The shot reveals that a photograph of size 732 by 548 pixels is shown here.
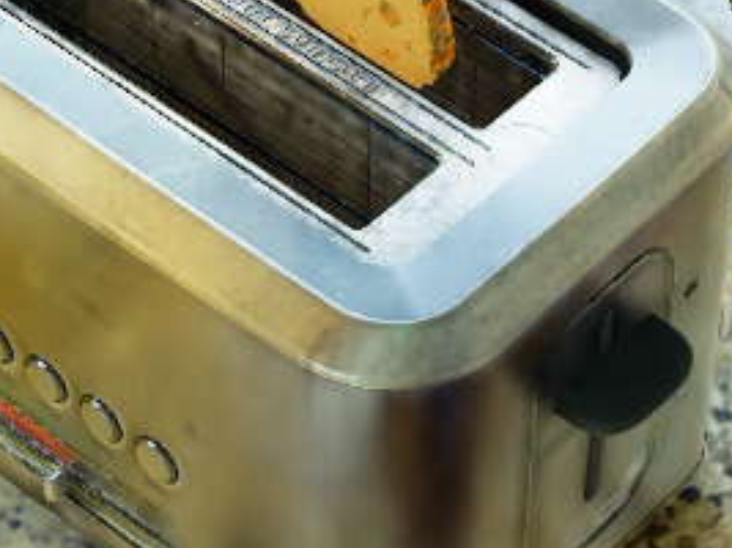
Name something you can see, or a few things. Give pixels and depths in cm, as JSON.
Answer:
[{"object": "silver bread toaster", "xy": [349, 349], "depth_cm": 95.1}]

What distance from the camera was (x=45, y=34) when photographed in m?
1.038

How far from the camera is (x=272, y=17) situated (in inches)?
41.15

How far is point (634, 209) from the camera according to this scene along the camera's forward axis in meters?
0.992

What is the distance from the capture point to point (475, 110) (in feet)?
3.570

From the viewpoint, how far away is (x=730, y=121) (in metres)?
1.016

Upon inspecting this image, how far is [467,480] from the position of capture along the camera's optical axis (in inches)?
39.18

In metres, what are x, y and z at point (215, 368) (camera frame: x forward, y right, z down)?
(0.992, -0.043, 0.027)

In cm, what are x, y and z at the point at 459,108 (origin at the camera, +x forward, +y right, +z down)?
(109.4, 3.0, -5.3)

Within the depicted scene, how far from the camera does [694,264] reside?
1046mm

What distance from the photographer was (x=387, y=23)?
104.0 cm

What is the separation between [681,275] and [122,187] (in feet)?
0.578
